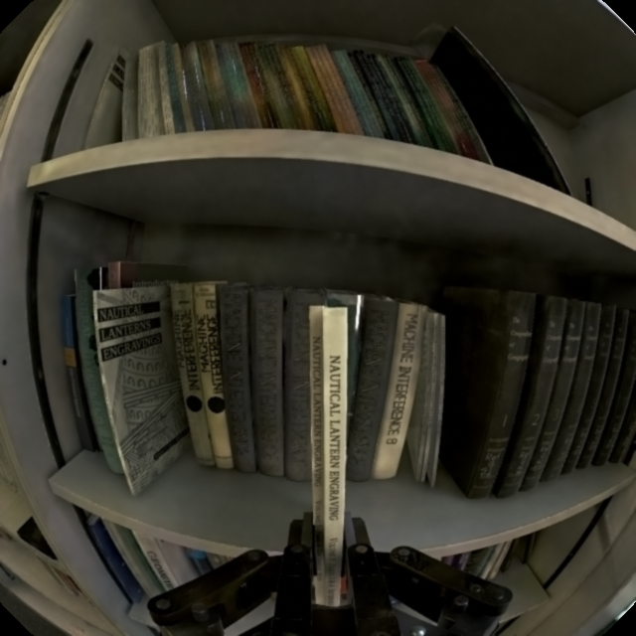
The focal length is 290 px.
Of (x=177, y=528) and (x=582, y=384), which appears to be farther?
(x=582, y=384)

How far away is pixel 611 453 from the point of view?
1.019 feet

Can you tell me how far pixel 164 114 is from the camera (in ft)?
0.876

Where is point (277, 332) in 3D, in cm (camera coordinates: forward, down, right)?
(33.9, 1.7, -4.7)

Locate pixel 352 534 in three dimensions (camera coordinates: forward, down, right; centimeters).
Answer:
(11.8, 10.7, 1.7)

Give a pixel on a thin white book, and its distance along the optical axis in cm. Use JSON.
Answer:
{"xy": [333, 486], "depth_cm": 10.5}

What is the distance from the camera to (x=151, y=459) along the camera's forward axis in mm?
306

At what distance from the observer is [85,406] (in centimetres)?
31.0

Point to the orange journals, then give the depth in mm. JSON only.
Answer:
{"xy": [329, 70], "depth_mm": 289}

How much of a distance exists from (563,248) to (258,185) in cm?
40.4

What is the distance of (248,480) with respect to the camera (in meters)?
0.348

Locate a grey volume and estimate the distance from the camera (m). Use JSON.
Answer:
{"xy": [234, 369], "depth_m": 0.343}

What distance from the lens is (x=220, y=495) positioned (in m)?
0.308

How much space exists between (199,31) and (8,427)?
2.389 ft

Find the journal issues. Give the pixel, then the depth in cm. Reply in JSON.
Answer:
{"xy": [243, 98], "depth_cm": 28.1}

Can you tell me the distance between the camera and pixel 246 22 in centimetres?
34.6

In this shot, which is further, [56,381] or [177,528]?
[56,381]

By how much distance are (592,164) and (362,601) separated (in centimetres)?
85.1

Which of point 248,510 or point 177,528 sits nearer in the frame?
point 177,528

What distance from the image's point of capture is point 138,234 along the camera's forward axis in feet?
1.520

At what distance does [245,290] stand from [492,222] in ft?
0.963
